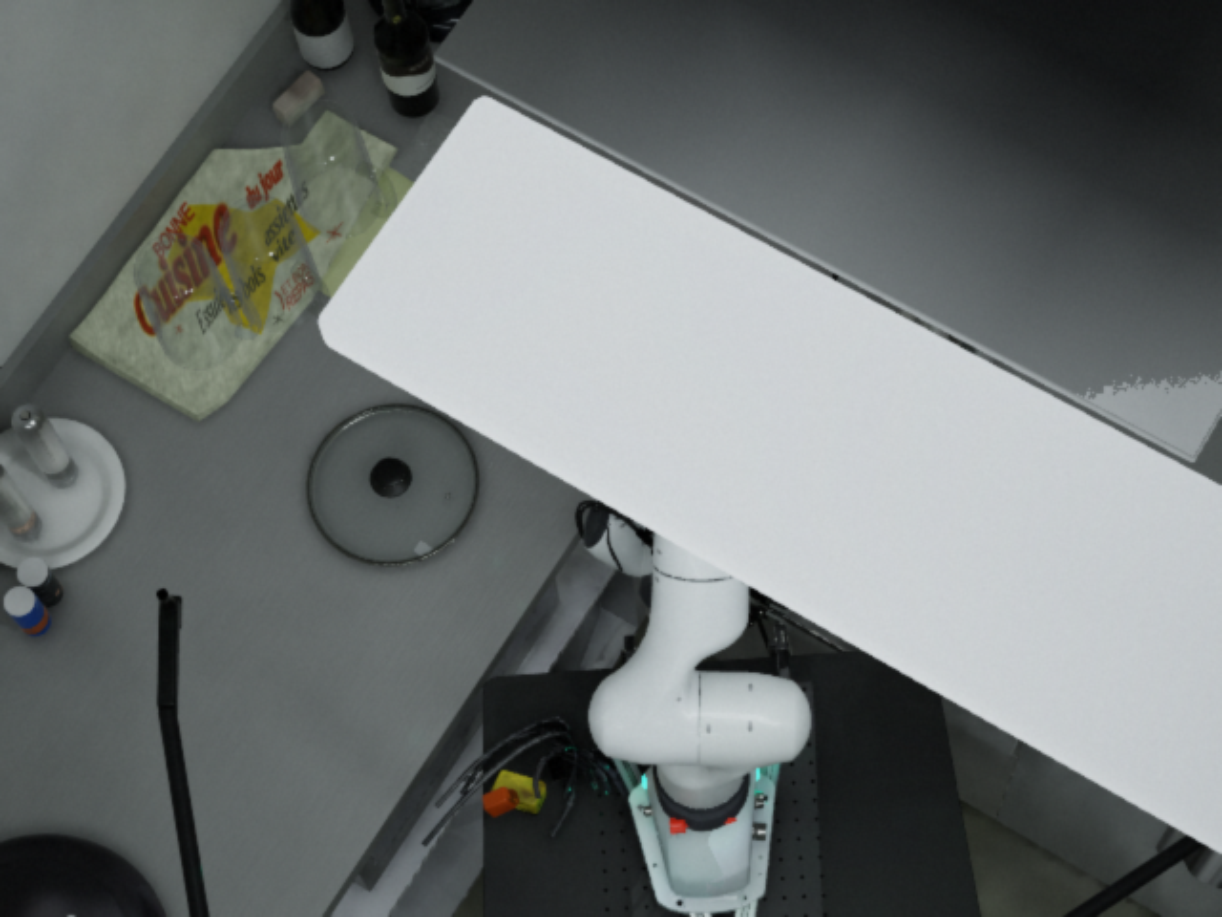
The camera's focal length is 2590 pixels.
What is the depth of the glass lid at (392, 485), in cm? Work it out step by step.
Physical size ≈ 24.1 cm
Opposite edges: (305, 485), (479, 485)
Apparent size = 479 - 305 = 174 px
Distance = focal length · physical size / apparent size = 2590 · 24.1 / 174 = 358.7 cm
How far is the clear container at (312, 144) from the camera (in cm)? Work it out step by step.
Physical size ≈ 12.3 cm
Opposite edges: (293, 190), (366, 148)
Apparent size = √((366 - 293)² + (190 - 148)²) = 84 px
Distance = focal length · physical size / apparent size = 2590 · 12.3 / 84 = 379.3 cm
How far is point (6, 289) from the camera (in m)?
3.48
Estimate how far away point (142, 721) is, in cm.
347.7
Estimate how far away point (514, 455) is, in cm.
359.7
